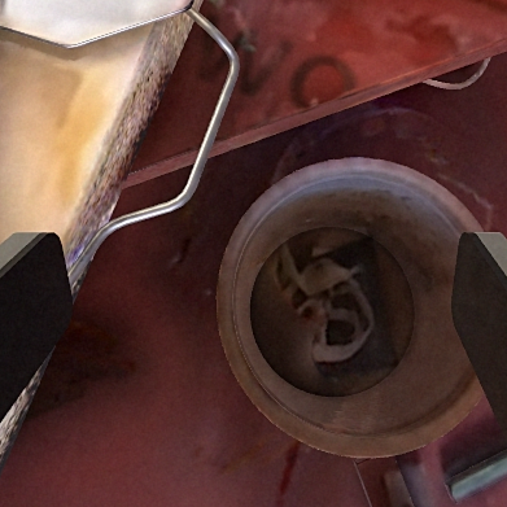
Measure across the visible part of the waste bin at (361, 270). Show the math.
Actual span ≈ 21.1 cm
Edges: (349, 158), (351, 457)
Span in pixels = √((351 - 349)² + (457 - 158)²) = 299 px
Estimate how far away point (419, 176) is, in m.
0.394
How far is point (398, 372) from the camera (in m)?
0.485
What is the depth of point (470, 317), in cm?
9.6
